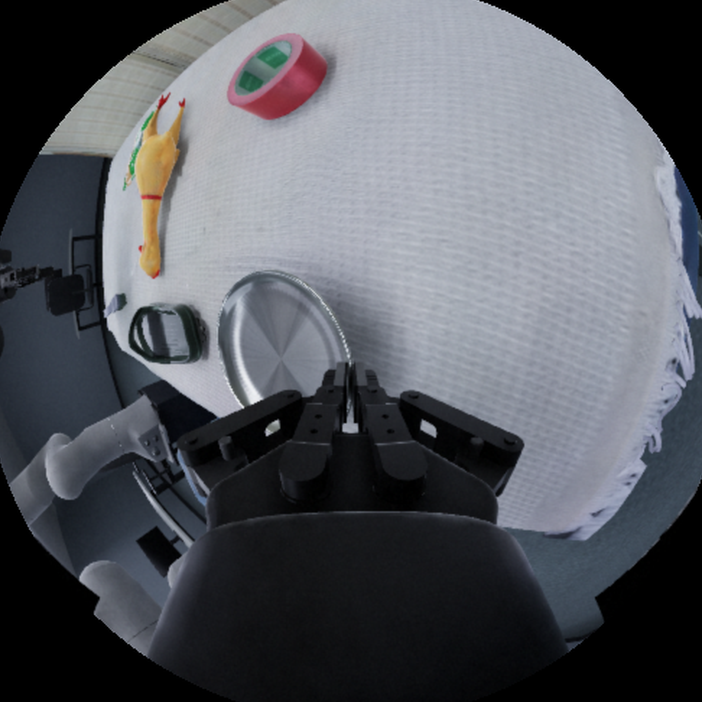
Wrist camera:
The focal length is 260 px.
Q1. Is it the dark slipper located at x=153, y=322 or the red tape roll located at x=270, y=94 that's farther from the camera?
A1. The dark slipper is farther.

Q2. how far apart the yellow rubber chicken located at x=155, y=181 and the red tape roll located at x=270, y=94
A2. My estimate is 25.4 centimeters.

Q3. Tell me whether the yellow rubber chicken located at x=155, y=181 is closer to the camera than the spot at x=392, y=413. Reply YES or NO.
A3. NO.

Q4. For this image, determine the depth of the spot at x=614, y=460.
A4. 12.9 centimeters from the camera.

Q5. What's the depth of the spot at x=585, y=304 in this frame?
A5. It's about 12.5 centimeters away.

